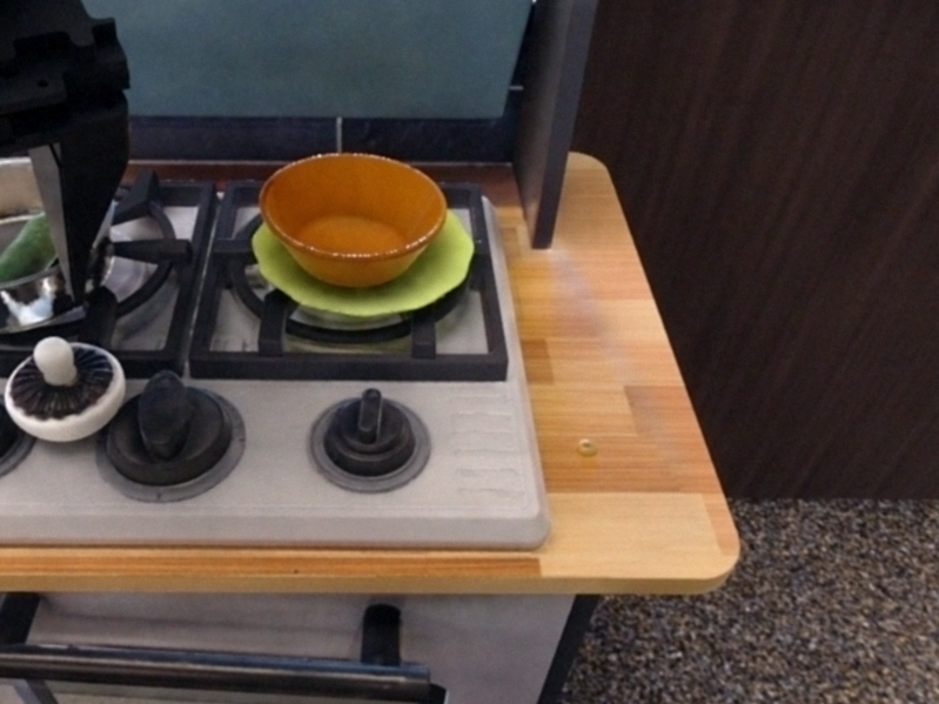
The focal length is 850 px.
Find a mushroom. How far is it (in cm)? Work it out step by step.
Pixel: (64, 409)
Edges: (29, 432), (103, 349)
Apparent size = sqrt((103 - 29)**2 + (432 - 349)**2) = 111 px
Physical size ~ 4.4 cm
Distance = focal length * physical size / apparent size = 850 * 4.4 / 111 = 33.7 cm
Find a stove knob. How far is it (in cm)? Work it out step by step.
Pixel: (146, 428)
Edges: (126, 478), (209, 395)
Apparent size = sqrt((209 - 126)**2 + (478 - 395)**2) = 117 px
Physical size ~ 4.6 cm
Distance = focal length * physical size / apparent size = 850 * 4.6 / 117 = 33.4 cm
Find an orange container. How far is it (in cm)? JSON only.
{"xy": [389, 219], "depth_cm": 39.6}
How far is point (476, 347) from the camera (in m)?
0.378
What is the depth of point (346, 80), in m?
0.430
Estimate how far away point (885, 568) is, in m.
0.923
